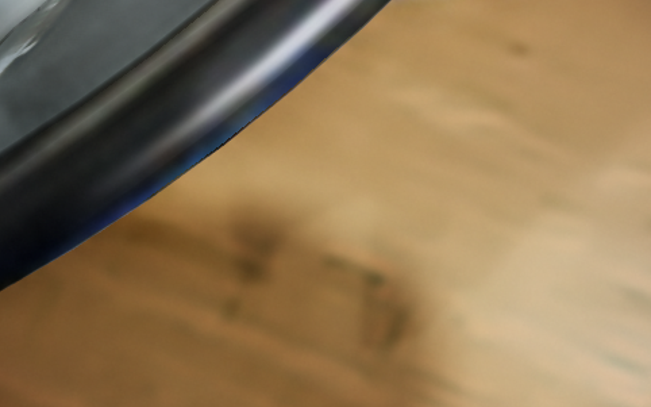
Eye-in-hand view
<question>Camera distance of point (184, 25), in centimetres?</question>
<answer>7.6 cm</answer>
<question>How far does point (50, 153) sit from point (22, 112), in centimetres?</question>
<answer>0.9 cm</answer>
<question>Taking depth into account, what's the distance between point (72, 53) and point (211, 15), in centimetres?</question>
<answer>1.7 cm</answer>
<question>Tell me the distance from the camera to point (211, 15). Report lengths in centimetres.</question>
<answer>7.6 cm</answer>
<question>how far away is point (72, 53) from the camera in this shot
Report lengths in centimetres.</question>
<answer>8.8 cm</answer>
<question>Depth of point (22, 112) from the viewer, in centimetres?</question>
<answer>8.3 cm</answer>
<question>What's the distance to point (312, 53) from the camera position, in centimetres?</question>
<answer>7.6 cm</answer>
